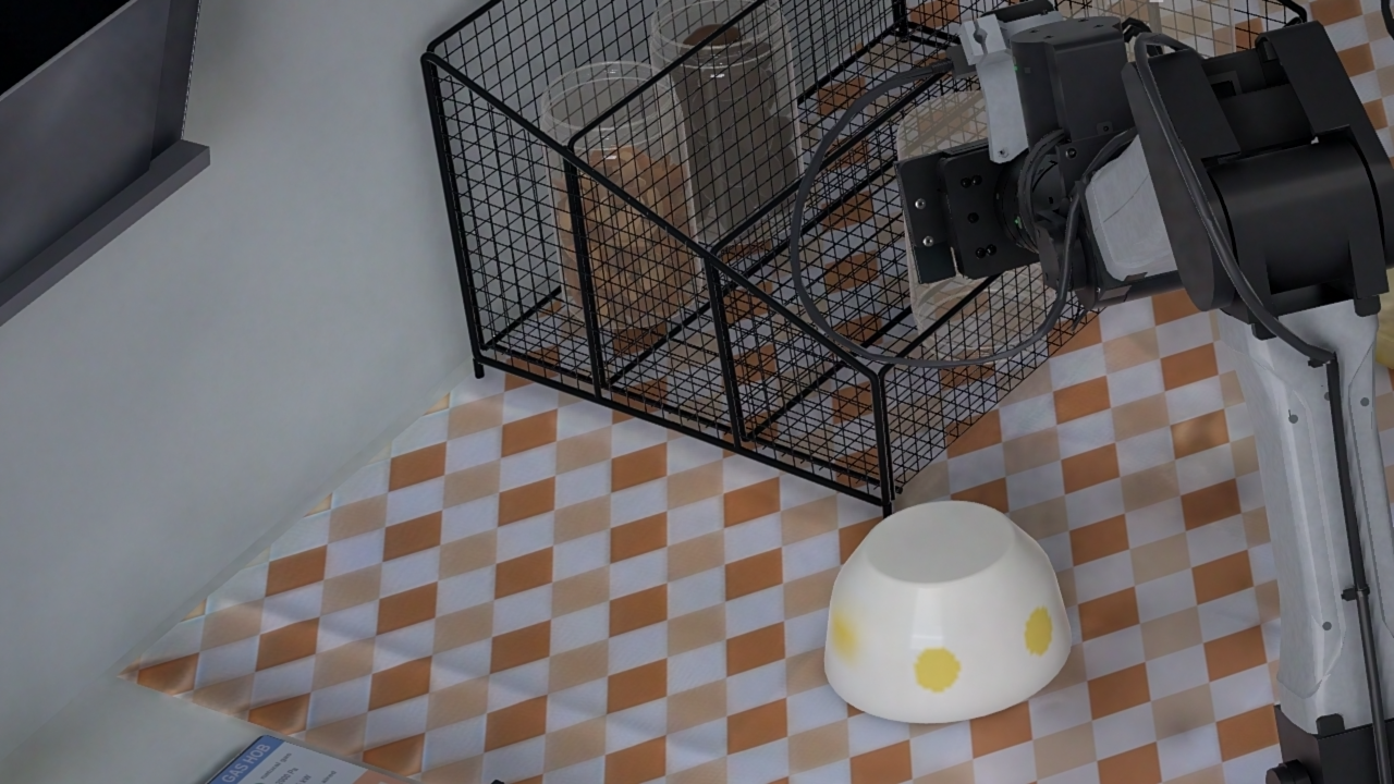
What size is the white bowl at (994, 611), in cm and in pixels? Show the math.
True span ≈ 12.1 cm
Edges: (829, 611), (1066, 611)
Span in pixels = 1066 - 829 = 237 px
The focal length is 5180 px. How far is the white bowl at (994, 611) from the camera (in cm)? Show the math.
Distance = focal length · true span / span in pixels = 5180 · 12.1 / 237 = 264.5 cm
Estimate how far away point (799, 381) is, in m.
2.75
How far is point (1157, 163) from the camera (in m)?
2.32
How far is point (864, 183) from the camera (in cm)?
301.9
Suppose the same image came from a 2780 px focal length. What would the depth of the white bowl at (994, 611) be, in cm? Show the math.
Distance = focal length · true span / span in pixels = 2780 · 12.1 / 237 = 141.9 cm
